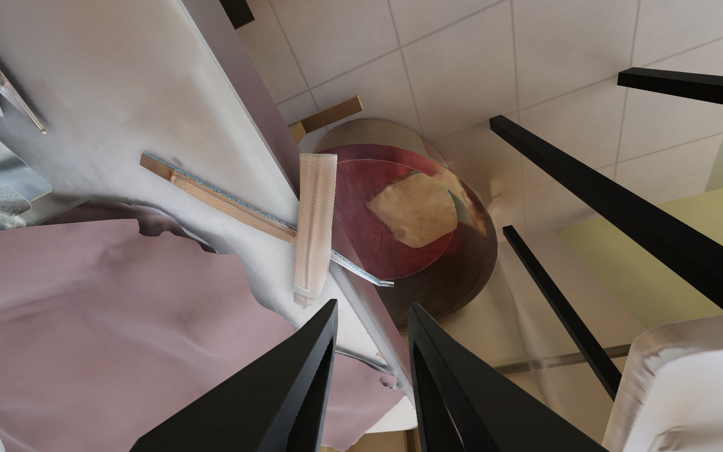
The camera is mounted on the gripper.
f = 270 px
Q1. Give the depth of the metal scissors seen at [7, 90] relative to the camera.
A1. 11.9 centimetres.

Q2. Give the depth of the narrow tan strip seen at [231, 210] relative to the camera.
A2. 15.4 centimetres.

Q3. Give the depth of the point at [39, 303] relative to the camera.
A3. 18.5 centimetres.

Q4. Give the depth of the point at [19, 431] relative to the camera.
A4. 22.1 centimetres.

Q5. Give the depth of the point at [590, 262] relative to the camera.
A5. 93.1 centimetres.

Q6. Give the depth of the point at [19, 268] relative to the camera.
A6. 12.2 centimetres.

